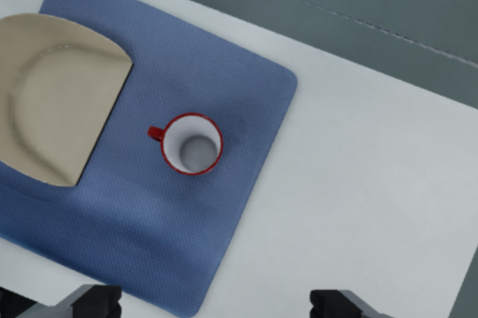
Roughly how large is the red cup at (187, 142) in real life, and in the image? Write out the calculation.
True span ≈ 7.0 cm
Endpoints: (177, 116), (200, 175)
Apparent span = sqrt((200 - 177)^2 + (175 - 116)^2) = 63 px
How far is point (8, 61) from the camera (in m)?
0.296
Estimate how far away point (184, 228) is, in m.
0.315
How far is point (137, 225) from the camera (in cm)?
31.7
